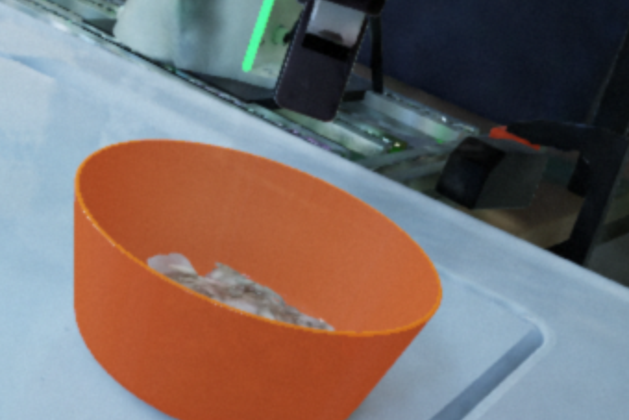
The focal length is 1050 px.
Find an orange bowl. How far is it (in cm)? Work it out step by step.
Location: (300, 367)
Endpoints: (74, 240), (405, 350)
Size in pixels = sqrt((405 - 74)**2 + (350 - 240)**2) = 349 px
Real size ~ 9.9 cm
Distance = focal length * real size / size in pixels = 1050 * 9.9 / 349 = 29.8 cm
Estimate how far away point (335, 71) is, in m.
0.355
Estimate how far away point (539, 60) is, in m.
1.043
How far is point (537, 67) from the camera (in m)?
1.045
